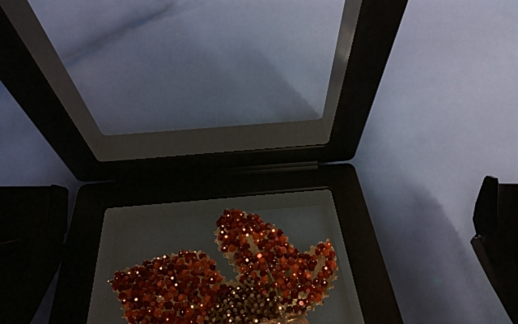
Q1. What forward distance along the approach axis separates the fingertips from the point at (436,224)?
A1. The point at (436,224): 1.1 cm.

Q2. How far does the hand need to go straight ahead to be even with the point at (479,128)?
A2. 3.7 cm forward.

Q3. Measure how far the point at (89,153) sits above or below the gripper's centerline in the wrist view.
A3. Looks like 1.3 cm up.

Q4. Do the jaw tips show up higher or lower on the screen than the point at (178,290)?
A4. In the camera image, the jaw tips appear higher than the point at (178,290).

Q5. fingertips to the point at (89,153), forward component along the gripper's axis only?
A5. That'd be 0.6 cm.

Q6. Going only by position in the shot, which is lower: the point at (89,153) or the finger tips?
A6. In the shot, the finger tips appear lower than the point at (89,153).

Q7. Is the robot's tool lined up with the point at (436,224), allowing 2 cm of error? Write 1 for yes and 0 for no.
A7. 0

